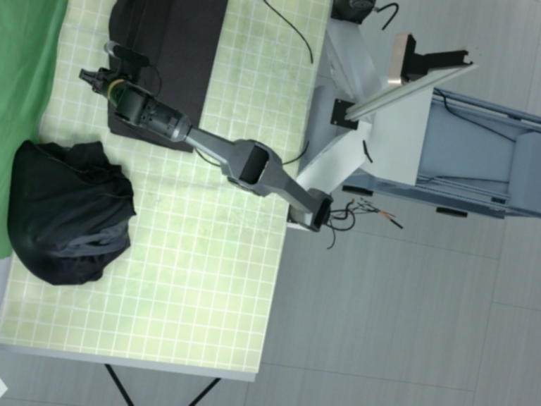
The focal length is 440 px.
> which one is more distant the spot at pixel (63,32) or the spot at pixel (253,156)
spot at pixel (63,32)
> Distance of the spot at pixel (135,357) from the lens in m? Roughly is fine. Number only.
1.14
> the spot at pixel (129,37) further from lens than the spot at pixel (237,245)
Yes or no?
no
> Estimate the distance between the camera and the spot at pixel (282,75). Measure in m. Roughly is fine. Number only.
1.22
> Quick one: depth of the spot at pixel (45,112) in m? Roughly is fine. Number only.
1.09
